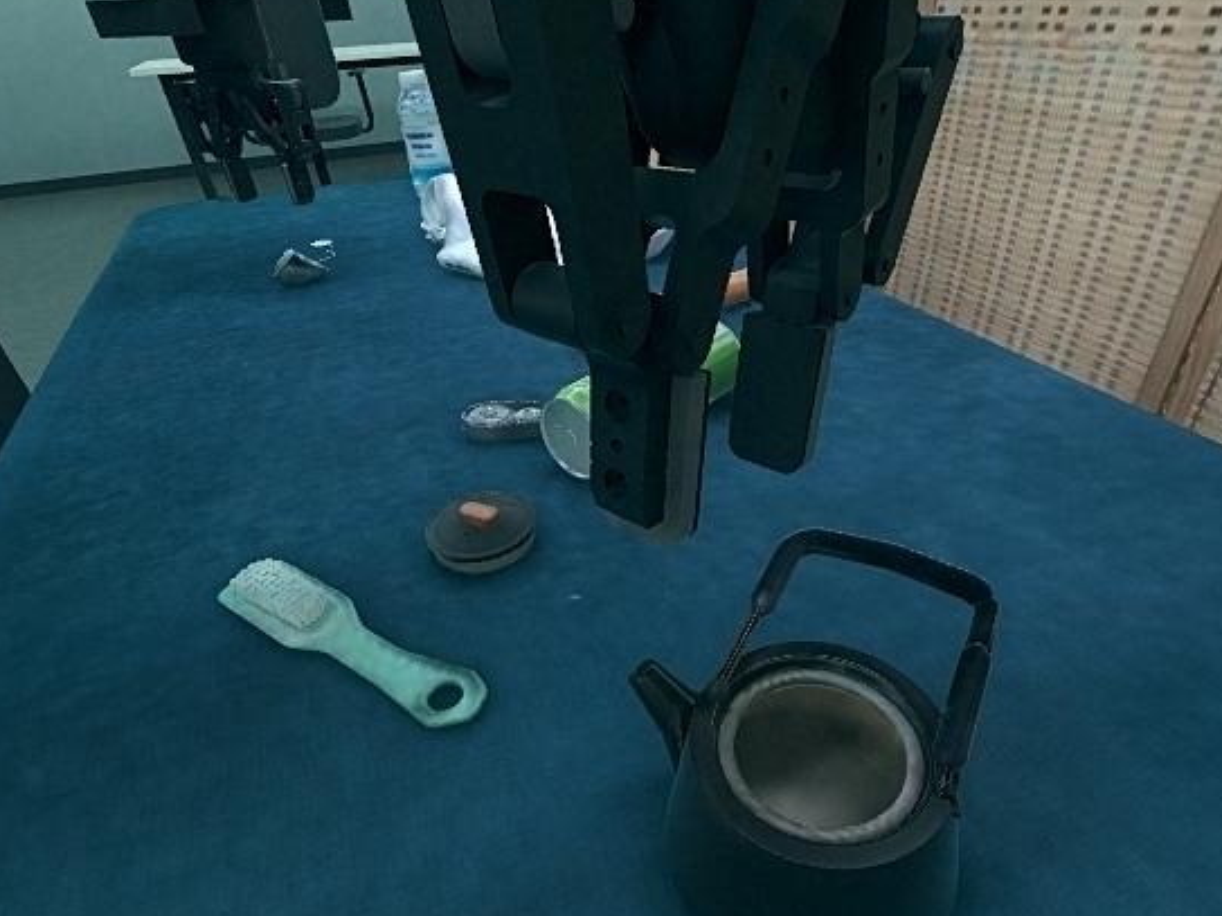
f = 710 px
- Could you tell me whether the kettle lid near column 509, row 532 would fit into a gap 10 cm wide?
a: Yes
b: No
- a: Yes
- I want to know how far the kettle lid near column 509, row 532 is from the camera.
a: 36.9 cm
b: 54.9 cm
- a: 36.9 cm
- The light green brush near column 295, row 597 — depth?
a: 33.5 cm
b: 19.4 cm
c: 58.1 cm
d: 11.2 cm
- a: 33.5 cm
